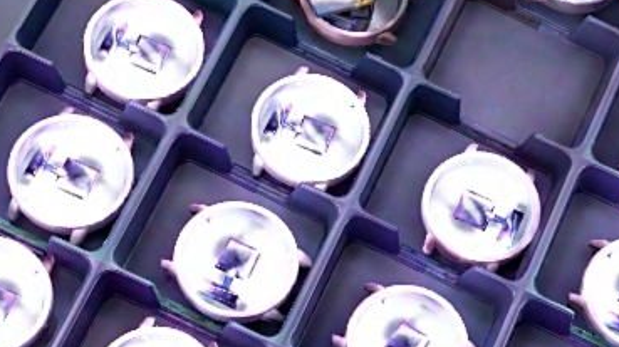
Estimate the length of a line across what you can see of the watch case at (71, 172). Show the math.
Real size: about 4.6 cm
Edge pixels: (46, 229), (95, 119)
Size in the image = sqrt((95 - 46)^2 + (229 - 119)^2) = 120 px
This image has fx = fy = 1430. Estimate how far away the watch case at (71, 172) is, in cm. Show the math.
Distance = focal length * real size / size in the image = 1430 * 4.6 / 120 = 54.8 cm
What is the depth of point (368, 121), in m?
0.540
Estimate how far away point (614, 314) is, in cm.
53.5
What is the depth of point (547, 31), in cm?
57.3
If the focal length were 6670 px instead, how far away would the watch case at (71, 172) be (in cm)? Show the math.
Distance = focal length * real size / size in the image = 6670 * 4.6 / 120 = 255.7 cm
